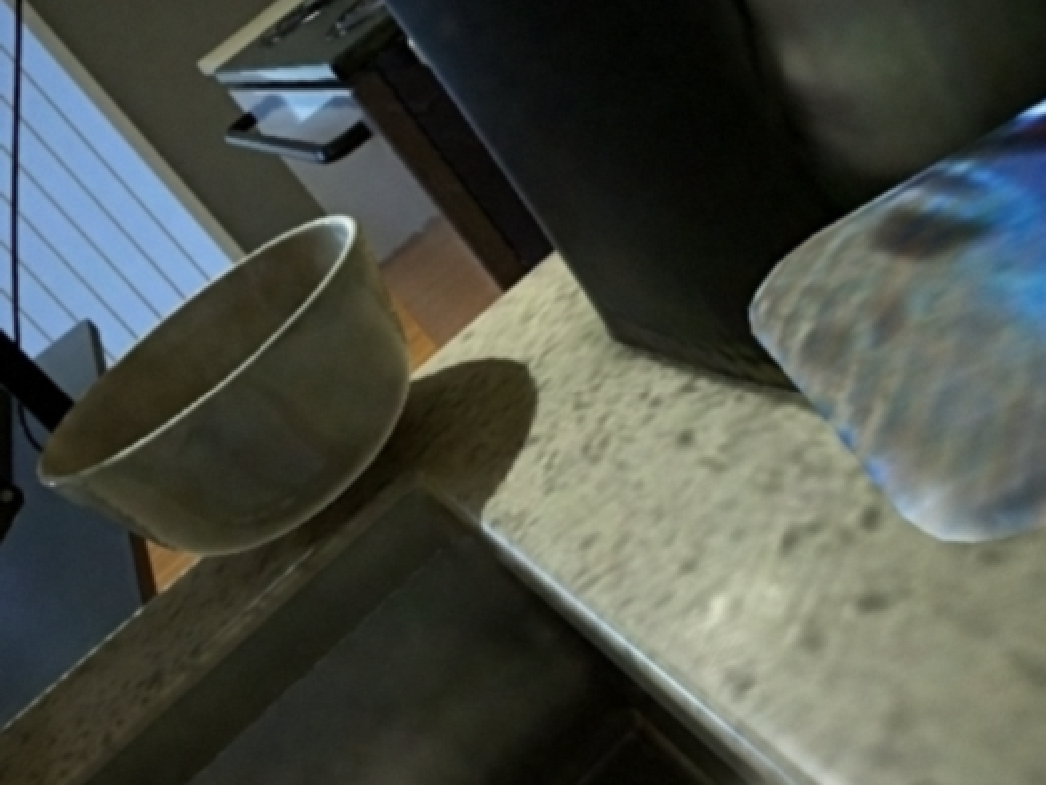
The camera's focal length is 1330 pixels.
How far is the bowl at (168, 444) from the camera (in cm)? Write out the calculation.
Actual size ≈ 13.2 cm
Edge pixels: (106, 517), (393, 302)
Apparent size = √((393 − 106)² + (517 − 302)²) = 359 px
Depth = focal length × actual size ÷ apparent size = 1330 × 13.2 ÷ 359 = 48.9 cm
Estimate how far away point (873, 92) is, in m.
0.291
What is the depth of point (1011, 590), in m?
0.289
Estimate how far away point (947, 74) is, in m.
0.285
